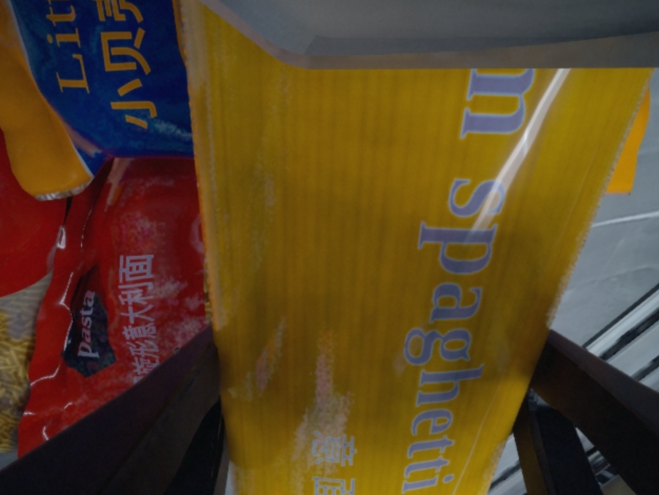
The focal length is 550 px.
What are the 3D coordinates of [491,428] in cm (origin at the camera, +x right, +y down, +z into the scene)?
(2.7, 3.0, 9.2)

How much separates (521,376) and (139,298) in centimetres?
16.6

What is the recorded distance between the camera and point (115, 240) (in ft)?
0.67

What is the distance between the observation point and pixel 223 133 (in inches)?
2.70

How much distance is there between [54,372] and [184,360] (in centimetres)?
19.9

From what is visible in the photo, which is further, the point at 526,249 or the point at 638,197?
the point at 638,197

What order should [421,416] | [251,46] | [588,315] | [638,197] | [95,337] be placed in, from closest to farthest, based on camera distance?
[251,46] → [421,416] → [95,337] → [638,197] → [588,315]

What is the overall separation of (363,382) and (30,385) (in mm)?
228

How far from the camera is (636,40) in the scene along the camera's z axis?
0.051ft

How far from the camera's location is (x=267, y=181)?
0.224 feet

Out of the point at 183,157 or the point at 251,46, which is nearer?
the point at 251,46

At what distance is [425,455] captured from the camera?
9.1 centimetres

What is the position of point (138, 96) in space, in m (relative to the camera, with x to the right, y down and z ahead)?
(-0.058, -0.046, 0.165)

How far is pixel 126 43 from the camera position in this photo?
16.0 cm

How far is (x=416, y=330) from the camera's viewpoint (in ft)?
0.25

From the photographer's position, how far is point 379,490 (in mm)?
94

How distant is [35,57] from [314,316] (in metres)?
0.15

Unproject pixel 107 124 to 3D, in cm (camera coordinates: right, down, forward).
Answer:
(-7.0, -3.9, 17.2)

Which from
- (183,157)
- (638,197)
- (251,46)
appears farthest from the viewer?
(638,197)

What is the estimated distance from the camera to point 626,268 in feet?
0.92

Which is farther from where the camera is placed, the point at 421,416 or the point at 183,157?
the point at 183,157

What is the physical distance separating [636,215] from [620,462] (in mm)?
229

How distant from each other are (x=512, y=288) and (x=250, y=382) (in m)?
0.04
